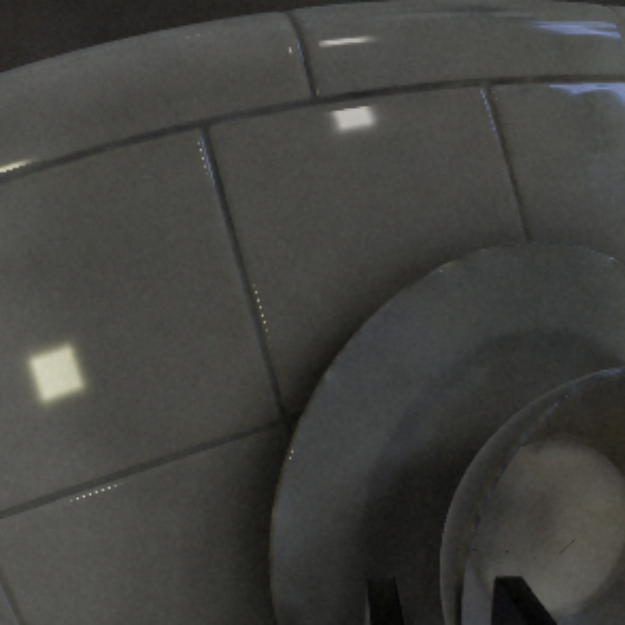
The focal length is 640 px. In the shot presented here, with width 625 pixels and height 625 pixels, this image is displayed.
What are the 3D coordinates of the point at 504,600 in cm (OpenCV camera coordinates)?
(4.7, 6.9, 13.8)

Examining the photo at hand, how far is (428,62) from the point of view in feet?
0.76

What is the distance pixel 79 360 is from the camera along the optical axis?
19.6 cm

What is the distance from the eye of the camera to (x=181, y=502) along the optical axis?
203 mm

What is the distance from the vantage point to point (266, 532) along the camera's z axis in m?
0.21

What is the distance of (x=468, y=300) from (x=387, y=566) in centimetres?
9.8

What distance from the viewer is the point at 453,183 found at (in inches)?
9.20

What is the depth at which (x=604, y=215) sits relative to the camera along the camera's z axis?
25.4 cm

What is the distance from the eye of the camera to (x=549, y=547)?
0.22 meters

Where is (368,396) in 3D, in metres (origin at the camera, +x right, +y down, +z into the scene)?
(0.018, 0.026, 0.199)

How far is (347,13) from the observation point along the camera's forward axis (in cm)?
22.4

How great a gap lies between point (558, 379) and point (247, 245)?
0.13m

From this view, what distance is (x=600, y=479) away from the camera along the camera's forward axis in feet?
0.73

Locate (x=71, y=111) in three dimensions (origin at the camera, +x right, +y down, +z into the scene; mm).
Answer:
(-79, -69, 196)

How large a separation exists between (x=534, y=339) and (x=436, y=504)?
71 mm

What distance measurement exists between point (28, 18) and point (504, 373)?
46.72 inches

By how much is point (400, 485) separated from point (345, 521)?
0.03 meters

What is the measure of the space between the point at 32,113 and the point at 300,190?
0.10 m
